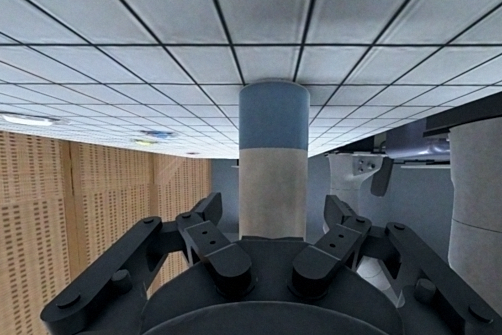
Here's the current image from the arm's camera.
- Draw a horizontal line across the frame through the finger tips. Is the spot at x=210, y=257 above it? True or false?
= false
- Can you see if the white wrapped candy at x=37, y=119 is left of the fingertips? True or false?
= true
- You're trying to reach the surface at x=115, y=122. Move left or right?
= left
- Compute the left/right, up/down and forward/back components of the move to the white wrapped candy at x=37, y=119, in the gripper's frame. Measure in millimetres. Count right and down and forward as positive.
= (-315, -66, +108)
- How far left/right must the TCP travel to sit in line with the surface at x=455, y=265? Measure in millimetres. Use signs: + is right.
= +275
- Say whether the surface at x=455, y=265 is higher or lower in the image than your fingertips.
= lower
